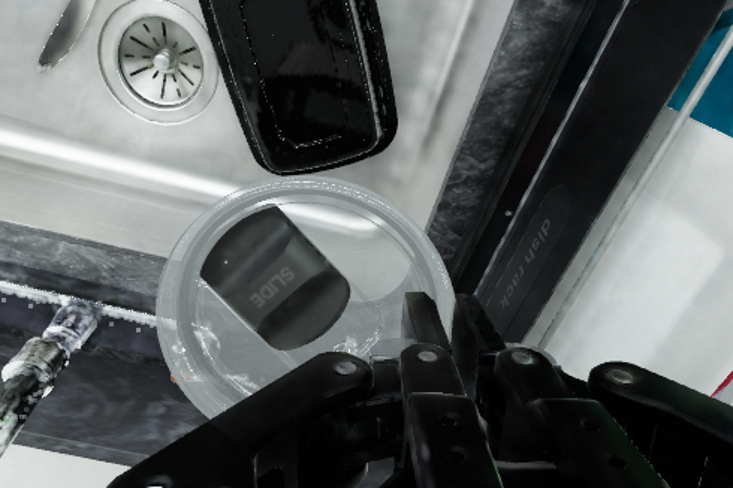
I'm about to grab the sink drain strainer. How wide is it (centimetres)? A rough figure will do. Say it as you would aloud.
Eight centimetres
